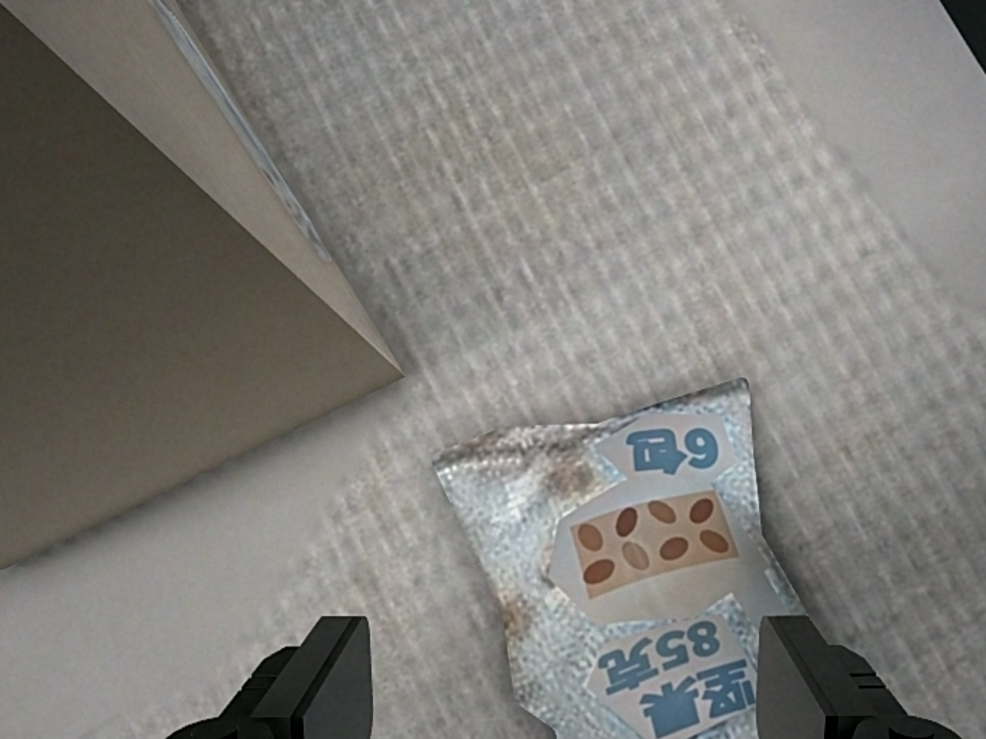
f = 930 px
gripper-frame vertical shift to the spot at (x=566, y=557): 2.7 centimeters down
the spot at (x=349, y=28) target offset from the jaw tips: 7.8 centimeters to the left, then 14.9 centimeters up, then 22.6 centimeters forward
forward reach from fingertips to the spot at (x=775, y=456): 16.9 centimeters
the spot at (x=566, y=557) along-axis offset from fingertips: 14.5 centimeters
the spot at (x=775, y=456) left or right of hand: right
